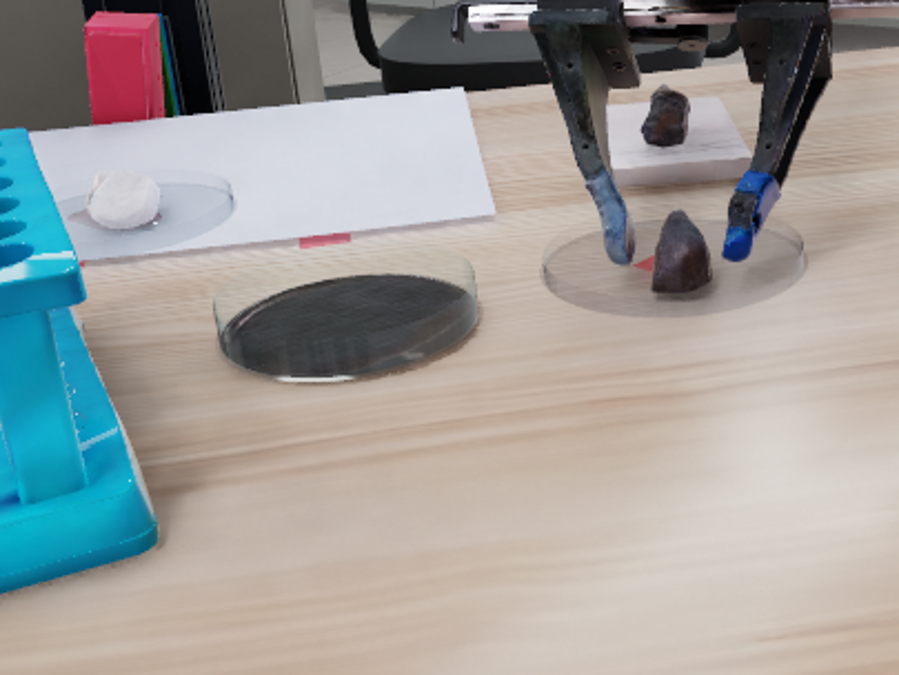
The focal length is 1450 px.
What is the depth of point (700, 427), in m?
0.403
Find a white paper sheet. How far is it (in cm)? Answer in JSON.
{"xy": [278, 198], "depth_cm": 61.2}
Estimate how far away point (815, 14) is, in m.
0.464
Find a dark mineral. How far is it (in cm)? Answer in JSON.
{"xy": [667, 107], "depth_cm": 61.4}
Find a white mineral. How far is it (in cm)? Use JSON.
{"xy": [116, 200], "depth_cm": 58.1}
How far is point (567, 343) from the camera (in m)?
0.462
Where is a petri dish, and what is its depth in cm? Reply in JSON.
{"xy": [358, 311], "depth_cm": 48.9}
